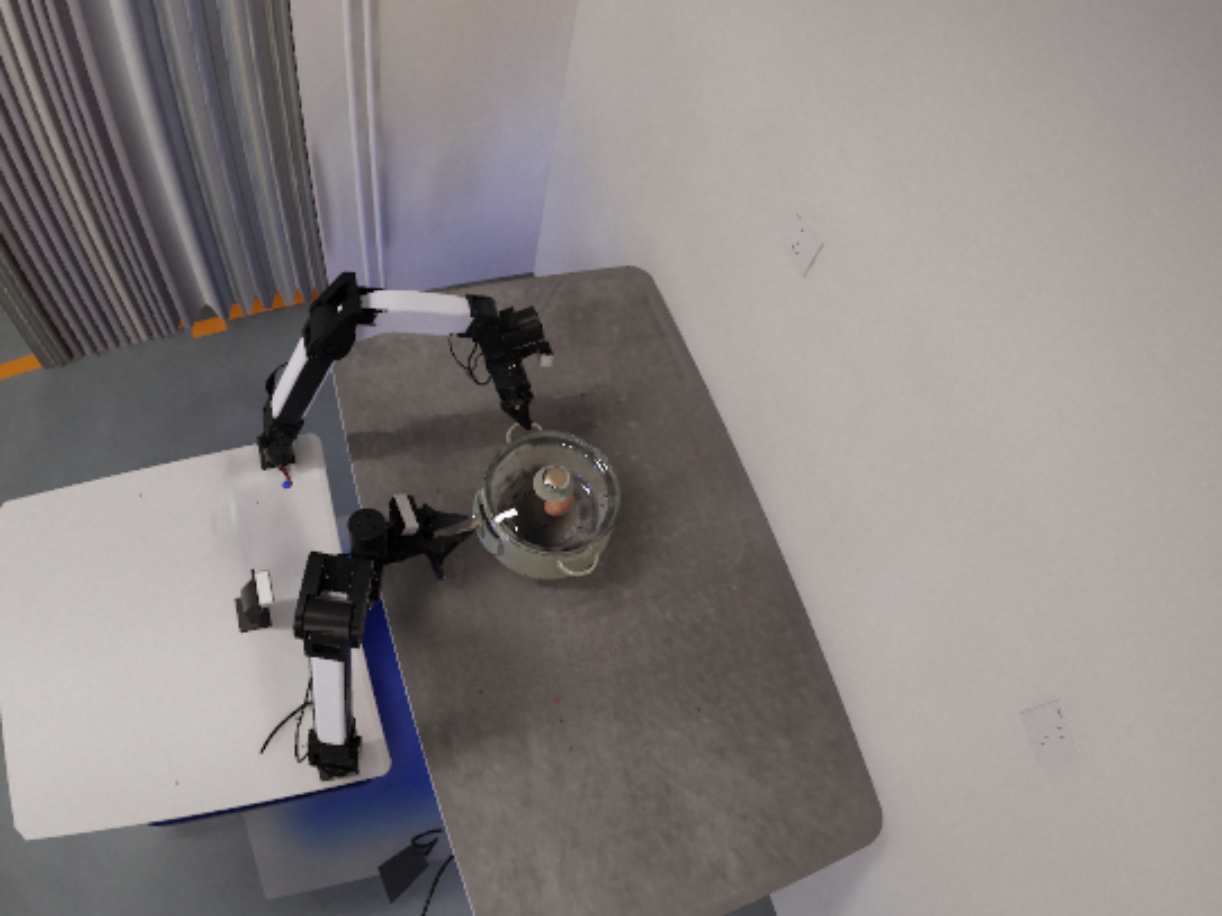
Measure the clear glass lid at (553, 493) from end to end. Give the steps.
Real size ≈ 23.4 cm
Edge pixels: (505, 445), (599, 540)
Apparent size = √((599 − 505)² + (540 − 445)²) = 134 px
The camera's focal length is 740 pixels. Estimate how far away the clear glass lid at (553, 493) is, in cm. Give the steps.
Depth = focal length × real size / apparent size = 740 × 23.4 / 134 = 129.2 cm
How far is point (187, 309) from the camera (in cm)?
226.1
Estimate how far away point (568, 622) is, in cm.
131.6
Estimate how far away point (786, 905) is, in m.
1.717
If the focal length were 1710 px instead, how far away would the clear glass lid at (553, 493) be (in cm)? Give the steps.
Depth = focal length × real size / apparent size = 1710 × 23.4 / 134 = 298.6 cm
